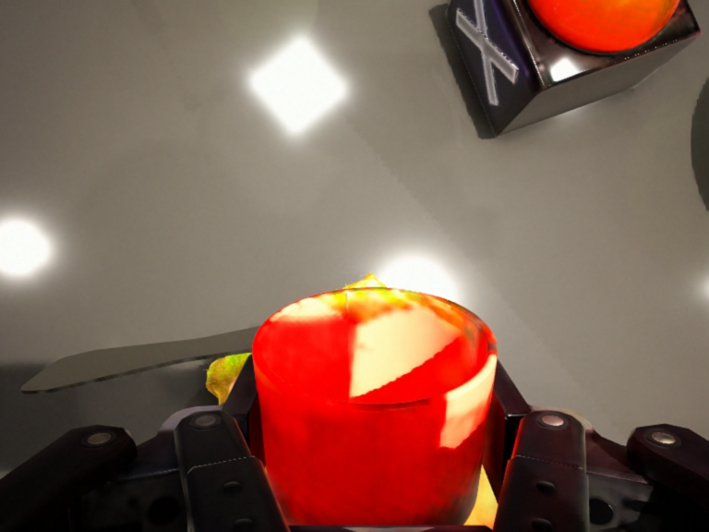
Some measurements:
Measure the point at x=126, y=466 to the point at x=234, y=519, straight line. Answer in cm. Reply in plain English. In the real scene, the point at x=126, y=466 and the point at x=234, y=519 are separated by 3.8 cm, point to point.
What's the range from the camera to the point at x=451, y=522? Answer in cm. Reply in plain English. The point at x=451, y=522 lies at roughly 12.8 cm from the camera.
Please identify which of the point at x=413, y=329 and the point at x=234, y=519 is nearest the camera. Reply in plain English. Of the point at x=234, y=519 and the point at x=413, y=329, the one nearer the lens is the point at x=234, y=519.
camera to the point at x=524, y=23 distance pls
Answer in cm. Reply in plain English. The point at x=524, y=23 appears at a camera distance of 32.4 cm.
